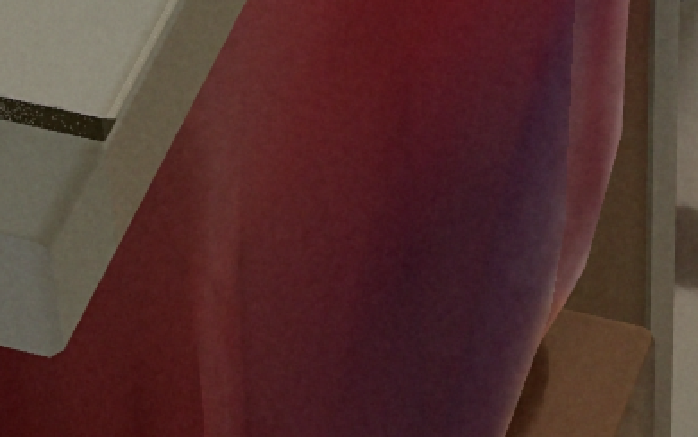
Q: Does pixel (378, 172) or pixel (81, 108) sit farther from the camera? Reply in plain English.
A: Between pixel (378, 172) and pixel (81, 108), the one lying at greater depth is pixel (378, 172).
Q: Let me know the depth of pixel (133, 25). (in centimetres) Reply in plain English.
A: From the look of it, pixel (133, 25) is 49.7 centimeters from the camera.
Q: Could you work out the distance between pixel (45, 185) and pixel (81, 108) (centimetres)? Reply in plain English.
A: The straight-line distance between pixel (45, 185) and pixel (81, 108) is 1.3 centimeters.
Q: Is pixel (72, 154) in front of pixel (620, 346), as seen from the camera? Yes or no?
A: yes
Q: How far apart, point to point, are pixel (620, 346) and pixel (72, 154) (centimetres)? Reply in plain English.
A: As the crow flies, pixel (620, 346) to pixel (72, 154) is 49.4 centimeters.
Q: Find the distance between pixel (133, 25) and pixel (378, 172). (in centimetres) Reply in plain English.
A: As the crow flies, pixel (133, 25) to pixel (378, 172) is 26.3 centimeters.
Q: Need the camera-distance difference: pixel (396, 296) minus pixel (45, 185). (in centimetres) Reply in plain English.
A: Along the optical axis, pixel (396, 296) is offset behind pixel (45, 185) by 30.2 centimeters.
